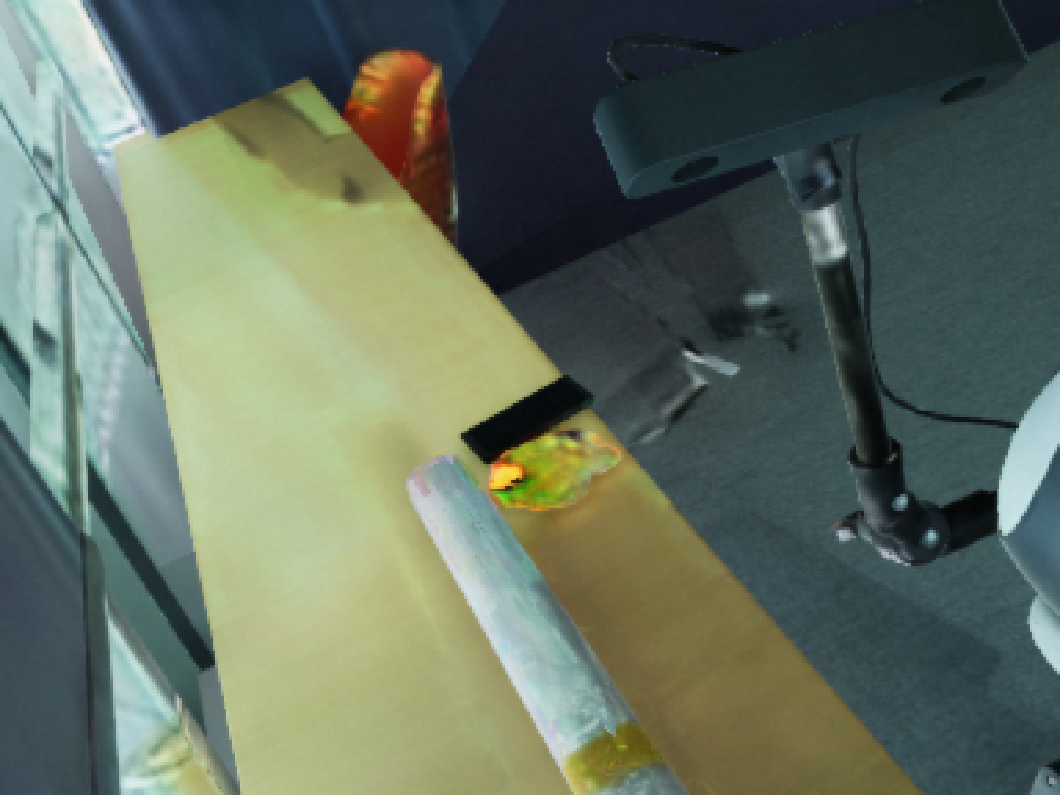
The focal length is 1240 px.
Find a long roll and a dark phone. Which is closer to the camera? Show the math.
Long roll: pixel (581, 688), depth ≈ 94.9 cm
Dark phone: pixel (531, 418), depth ≈ 139.0 cm
Depths: 94.9 < 139.0
Answer: long roll
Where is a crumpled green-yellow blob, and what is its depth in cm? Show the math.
Location: (572, 451)
Edges: (497, 494), (614, 447)
Span in pixels = sqrt((614 - 497)^2 + (494 - 447)^2) = 126 px
Physical span ≈ 13.1 cm
Distance = focal length * physical span / span in pixels = 1240 * 13.1 / 126 = 128.9 cm
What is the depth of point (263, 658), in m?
1.20
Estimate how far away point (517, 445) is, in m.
1.36
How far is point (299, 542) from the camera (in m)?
1.34
